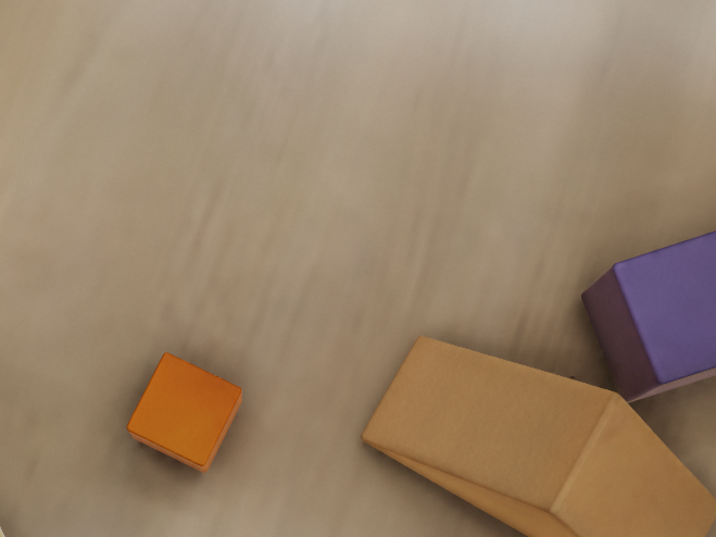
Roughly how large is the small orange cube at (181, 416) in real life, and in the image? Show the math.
Actual size ≈ 2.7 cm
Opposite edges: (164, 453), (205, 370)
Size in pixels = sqrt((205 - 164)^2 + (453 - 370)^2) = 93 px
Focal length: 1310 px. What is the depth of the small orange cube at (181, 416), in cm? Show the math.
Depth = focal length * actual size / size in pixels = 1310 * 2.7 / 93 = 38.0 cm
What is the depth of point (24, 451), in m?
0.402
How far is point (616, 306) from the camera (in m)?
0.372
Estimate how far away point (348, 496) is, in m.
0.396
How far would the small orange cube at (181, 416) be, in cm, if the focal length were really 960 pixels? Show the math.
Depth = focal length * actual size / size in pixels = 960 * 2.7 / 93 = 27.9 cm
